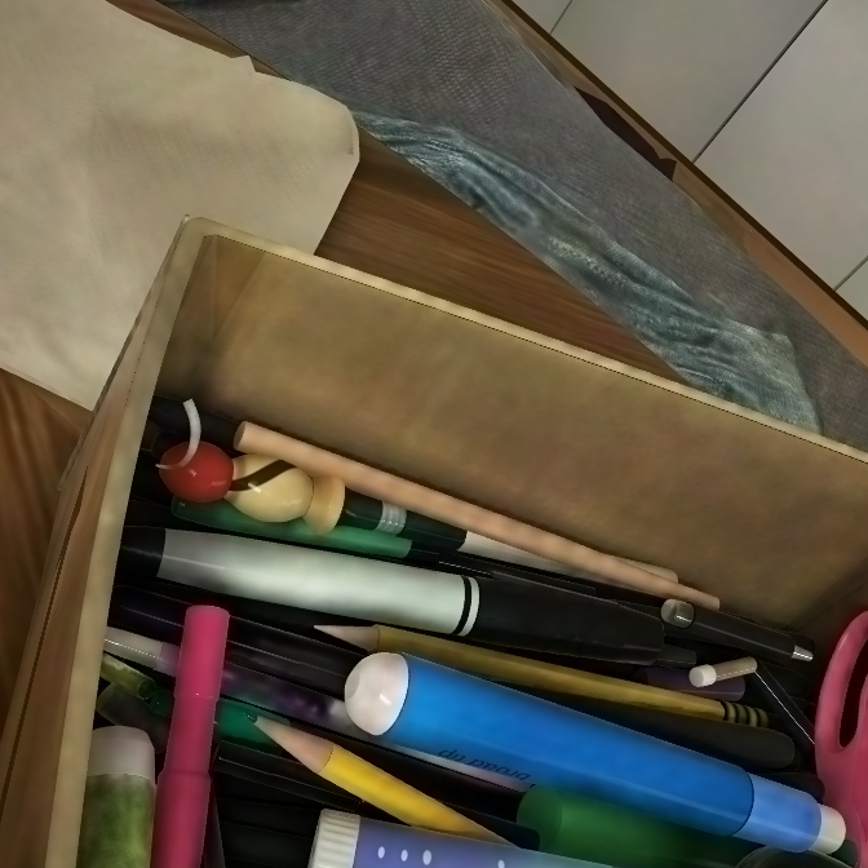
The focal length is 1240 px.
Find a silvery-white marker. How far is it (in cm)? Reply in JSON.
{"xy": [333, 589], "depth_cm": 28.1}
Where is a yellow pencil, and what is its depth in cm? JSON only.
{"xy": [403, 809], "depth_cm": 24.7}
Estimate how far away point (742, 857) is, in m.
0.30
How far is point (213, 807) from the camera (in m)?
0.25
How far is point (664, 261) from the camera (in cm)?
130.6
